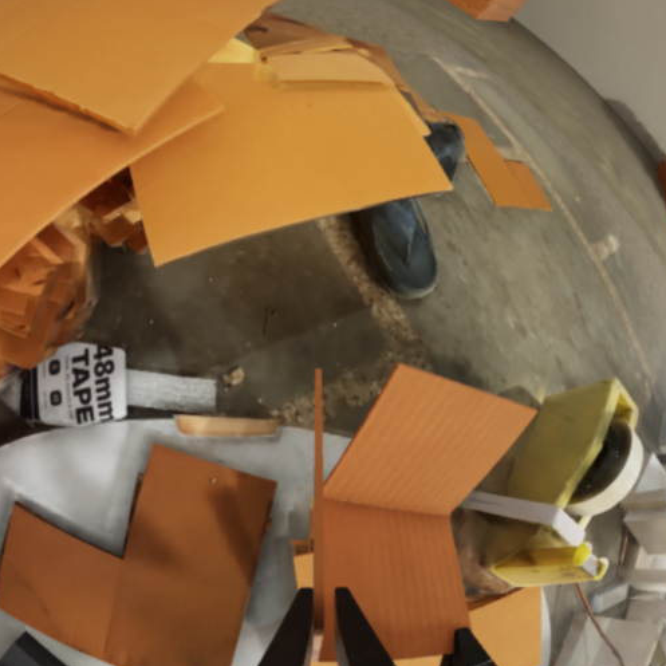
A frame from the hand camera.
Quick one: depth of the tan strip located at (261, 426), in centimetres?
37.6 centimetres
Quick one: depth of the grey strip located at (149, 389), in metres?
0.359 metres
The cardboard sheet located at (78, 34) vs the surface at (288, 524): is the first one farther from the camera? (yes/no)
No
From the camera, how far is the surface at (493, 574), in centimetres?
30.5 centimetres
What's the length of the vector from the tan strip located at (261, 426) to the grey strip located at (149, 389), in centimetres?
13.1 centimetres
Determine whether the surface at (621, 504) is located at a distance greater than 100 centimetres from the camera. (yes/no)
No
